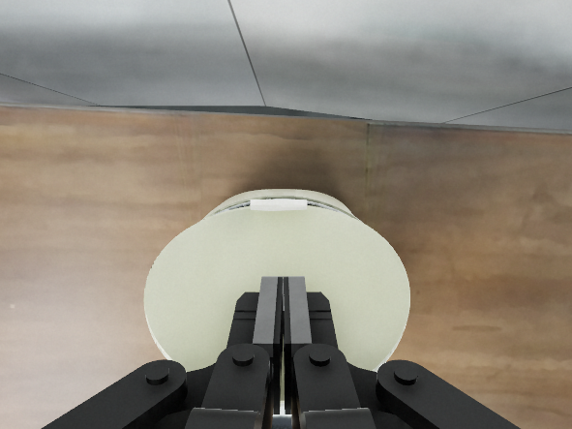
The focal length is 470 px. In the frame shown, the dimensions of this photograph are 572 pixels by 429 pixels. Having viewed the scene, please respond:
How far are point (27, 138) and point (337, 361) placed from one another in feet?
1.197

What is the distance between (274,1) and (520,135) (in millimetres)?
229

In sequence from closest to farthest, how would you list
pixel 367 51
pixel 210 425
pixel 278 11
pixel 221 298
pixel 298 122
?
pixel 210 425
pixel 221 298
pixel 298 122
pixel 278 11
pixel 367 51

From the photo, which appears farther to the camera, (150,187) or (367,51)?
(367,51)

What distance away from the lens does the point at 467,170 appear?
382mm

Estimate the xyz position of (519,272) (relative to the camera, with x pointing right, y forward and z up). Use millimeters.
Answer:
(196, 391, -49)

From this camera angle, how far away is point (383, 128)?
378 mm

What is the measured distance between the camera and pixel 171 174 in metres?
0.382

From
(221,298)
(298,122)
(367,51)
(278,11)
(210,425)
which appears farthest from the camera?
(367,51)

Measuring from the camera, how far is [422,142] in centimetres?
37.9

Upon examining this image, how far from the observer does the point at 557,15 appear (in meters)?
0.343

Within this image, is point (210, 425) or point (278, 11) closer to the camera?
point (210, 425)

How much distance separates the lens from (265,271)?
0.177 metres

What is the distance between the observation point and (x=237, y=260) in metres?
0.182

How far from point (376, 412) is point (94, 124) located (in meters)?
0.348

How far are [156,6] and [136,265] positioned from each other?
0.227 metres

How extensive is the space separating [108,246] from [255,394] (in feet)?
1.066

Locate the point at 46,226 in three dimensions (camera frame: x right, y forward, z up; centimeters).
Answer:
(-19.9, 38.6, -1.0)

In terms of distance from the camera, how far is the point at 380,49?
1.613ft

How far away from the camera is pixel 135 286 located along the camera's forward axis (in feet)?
1.286

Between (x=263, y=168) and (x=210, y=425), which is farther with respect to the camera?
(x=263, y=168)

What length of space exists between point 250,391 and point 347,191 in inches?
11.73

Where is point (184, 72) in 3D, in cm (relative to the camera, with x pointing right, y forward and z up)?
(-15.4, 70.2, 21.5)
